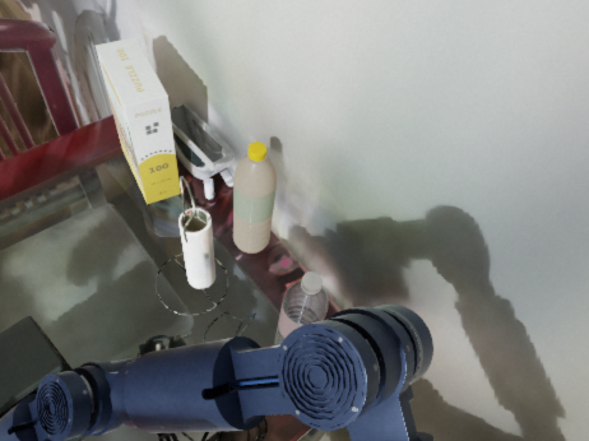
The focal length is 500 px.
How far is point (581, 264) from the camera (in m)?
0.506
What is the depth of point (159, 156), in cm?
94.7
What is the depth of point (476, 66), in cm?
48.4
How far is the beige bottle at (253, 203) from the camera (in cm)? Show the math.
Real size ≈ 7.2 cm
Edges: (233, 203), (274, 203)
Size in the image = 274 - 233 = 41 px
Distance = focal length × real size / size in the image = 500 × 7.2 / 41 = 87.8 cm
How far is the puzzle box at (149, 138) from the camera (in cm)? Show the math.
Real size ≈ 30.7 cm
Edges: (123, 39), (165, 198)
Size in the image = √((165 - 123)² + (198 - 39)²) = 164 px
Distance = focal length × real size / size in the image = 500 × 30.7 / 164 = 93.6 cm
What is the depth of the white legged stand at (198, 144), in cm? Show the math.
Real size ≈ 19.6 cm
Edges: (174, 108), (228, 186)
Size in the image = √((228 - 174)² + (186 - 108)²) = 95 px
Distance = focal length × real size / size in the image = 500 × 19.6 / 95 = 103.2 cm
